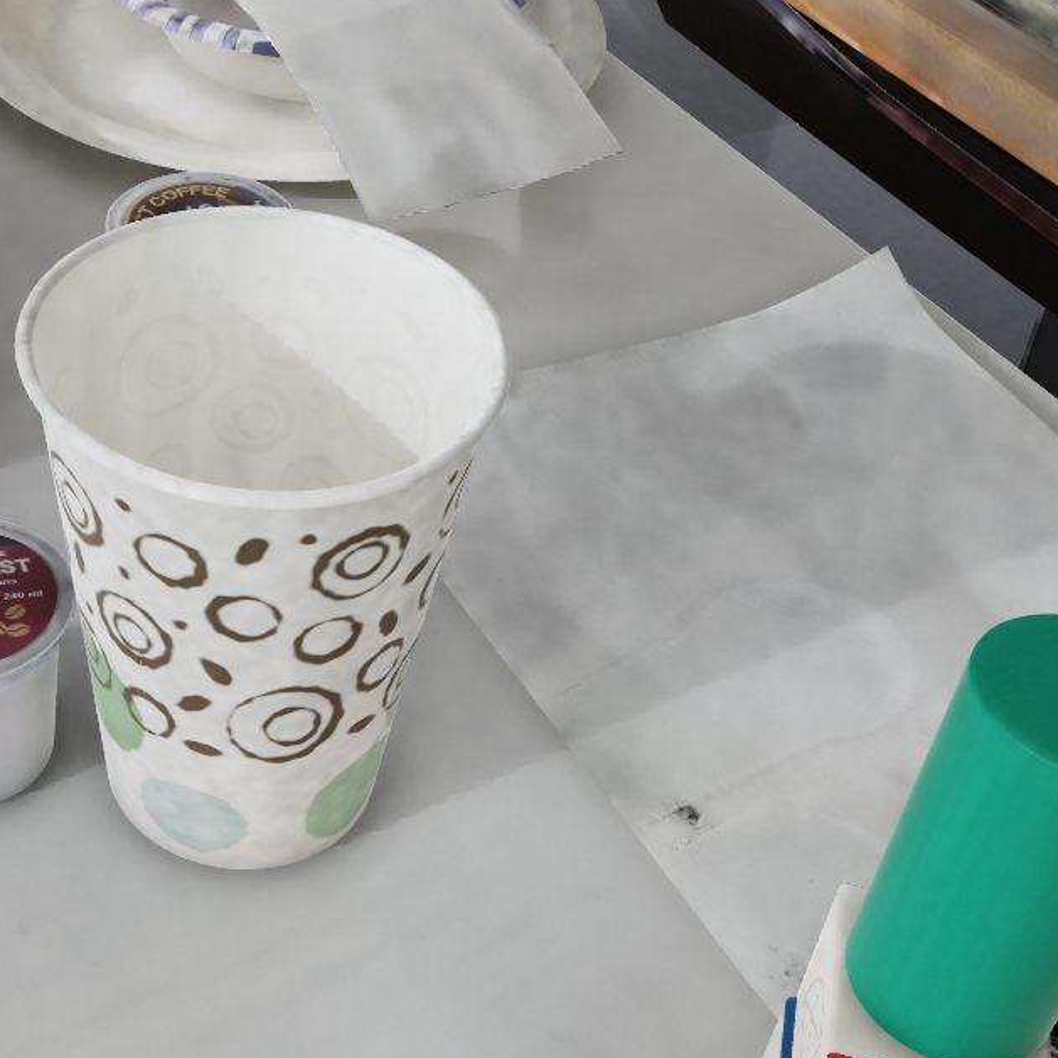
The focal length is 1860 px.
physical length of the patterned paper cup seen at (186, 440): 12.6 centimeters
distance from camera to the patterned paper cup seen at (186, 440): 39.1 centimeters
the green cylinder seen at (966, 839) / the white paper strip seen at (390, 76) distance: 36.4 centimeters
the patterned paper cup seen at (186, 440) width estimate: 7.4 centimeters
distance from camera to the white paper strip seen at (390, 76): 55.3 centimeters
